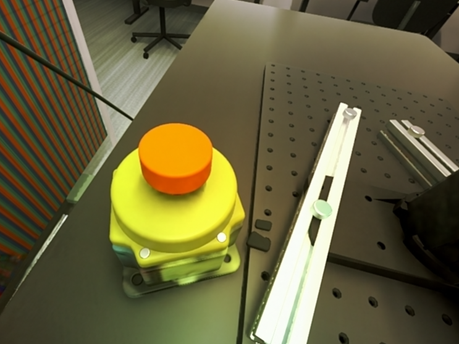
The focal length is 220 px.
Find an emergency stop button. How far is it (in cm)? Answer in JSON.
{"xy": [172, 187], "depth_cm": 11.0}
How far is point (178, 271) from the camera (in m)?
0.138
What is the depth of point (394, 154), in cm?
25.4
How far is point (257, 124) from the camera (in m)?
0.283
